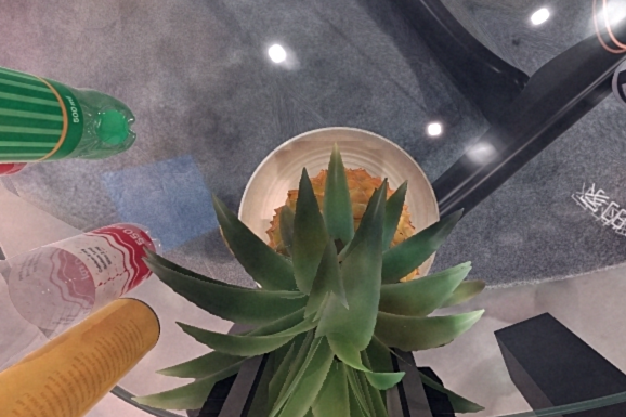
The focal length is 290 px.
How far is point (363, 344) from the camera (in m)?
0.075
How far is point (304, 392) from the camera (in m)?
0.068
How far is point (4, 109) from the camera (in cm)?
17.3
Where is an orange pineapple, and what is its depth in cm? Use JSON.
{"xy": [364, 233], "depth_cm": 5.9}
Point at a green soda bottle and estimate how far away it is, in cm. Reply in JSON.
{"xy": [30, 100], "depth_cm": 18.8}
